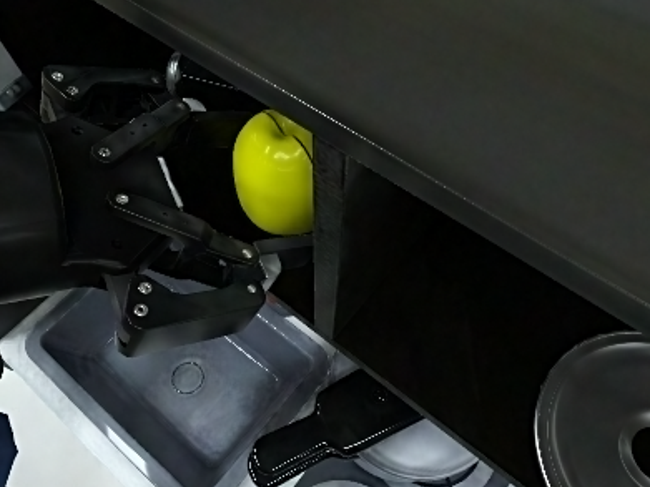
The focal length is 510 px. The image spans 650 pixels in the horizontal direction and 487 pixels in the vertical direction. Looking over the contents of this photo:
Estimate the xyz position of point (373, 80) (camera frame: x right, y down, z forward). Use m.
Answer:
(0.012, -0.043, 0.137)

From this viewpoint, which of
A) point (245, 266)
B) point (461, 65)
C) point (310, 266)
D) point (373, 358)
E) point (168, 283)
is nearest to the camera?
point (461, 65)

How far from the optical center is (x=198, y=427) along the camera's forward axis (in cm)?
50.1

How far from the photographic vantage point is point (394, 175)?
0.129 m

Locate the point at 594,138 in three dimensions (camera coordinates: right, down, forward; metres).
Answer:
(0.064, -0.025, 0.127)

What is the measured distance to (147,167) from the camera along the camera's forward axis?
0.228 m

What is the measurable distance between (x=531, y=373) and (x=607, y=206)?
168 millimetres

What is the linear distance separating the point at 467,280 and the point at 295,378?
0.270 meters

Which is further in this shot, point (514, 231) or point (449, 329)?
point (449, 329)

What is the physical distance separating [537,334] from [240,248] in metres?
0.164

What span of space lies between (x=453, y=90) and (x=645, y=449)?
0.213 meters

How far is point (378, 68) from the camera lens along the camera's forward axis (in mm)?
139

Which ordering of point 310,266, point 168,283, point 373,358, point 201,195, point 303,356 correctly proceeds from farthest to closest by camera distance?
point 168,283 → point 303,356 → point 201,195 → point 310,266 → point 373,358

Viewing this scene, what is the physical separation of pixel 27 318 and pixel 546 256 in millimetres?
518

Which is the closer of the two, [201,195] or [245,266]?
[245,266]

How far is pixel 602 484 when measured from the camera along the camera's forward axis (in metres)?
0.234

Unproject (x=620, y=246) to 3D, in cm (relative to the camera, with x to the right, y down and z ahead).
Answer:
(6.3, 0.1, 11.2)

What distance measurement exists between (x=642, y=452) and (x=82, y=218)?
0.274 metres

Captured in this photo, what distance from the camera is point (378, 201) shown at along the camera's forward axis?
0.611 ft

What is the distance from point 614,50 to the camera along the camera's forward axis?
0.142 meters

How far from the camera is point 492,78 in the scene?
5.39 inches

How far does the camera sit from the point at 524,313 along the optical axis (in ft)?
0.913
